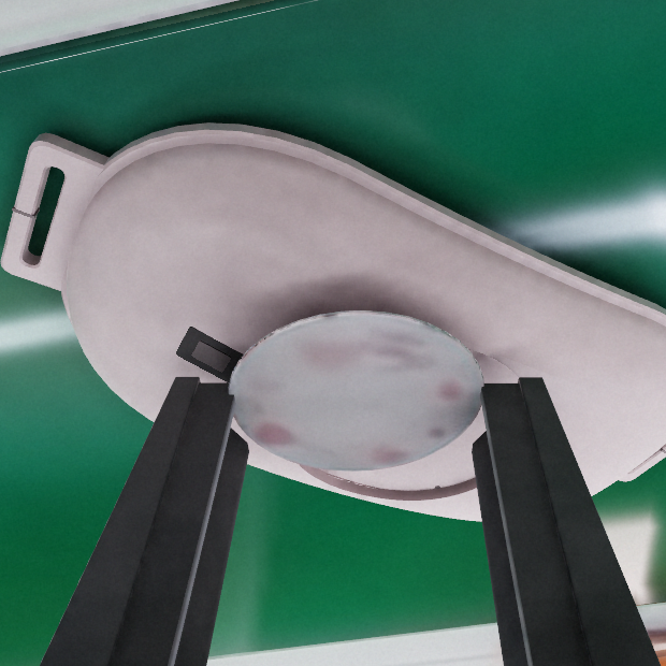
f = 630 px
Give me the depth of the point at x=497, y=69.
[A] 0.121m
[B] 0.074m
A
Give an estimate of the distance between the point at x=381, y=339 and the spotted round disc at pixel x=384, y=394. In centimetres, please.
1.6cm
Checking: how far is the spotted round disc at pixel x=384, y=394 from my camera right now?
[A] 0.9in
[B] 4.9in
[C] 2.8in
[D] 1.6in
B
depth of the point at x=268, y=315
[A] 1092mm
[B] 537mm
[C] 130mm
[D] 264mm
C
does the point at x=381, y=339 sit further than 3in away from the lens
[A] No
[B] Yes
B
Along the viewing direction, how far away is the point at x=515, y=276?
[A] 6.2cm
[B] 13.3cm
B
